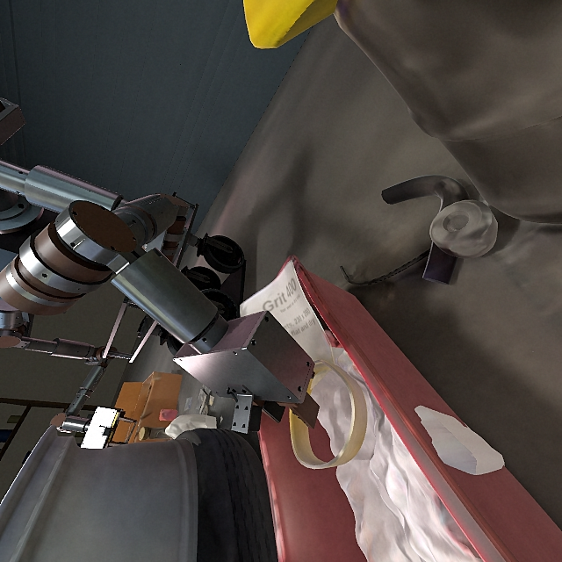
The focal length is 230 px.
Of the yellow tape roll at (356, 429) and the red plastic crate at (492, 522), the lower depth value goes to the red plastic crate.
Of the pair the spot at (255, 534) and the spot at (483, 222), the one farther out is the spot at (255, 534).
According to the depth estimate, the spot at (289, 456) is 12.1 in from the camera.
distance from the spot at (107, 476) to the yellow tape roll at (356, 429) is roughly 16.5 in
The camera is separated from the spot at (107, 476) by 14.8 in.
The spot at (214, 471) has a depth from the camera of 16.3 in.
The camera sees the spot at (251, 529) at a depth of 14.2 in.
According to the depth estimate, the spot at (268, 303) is 16.4 in from the camera.
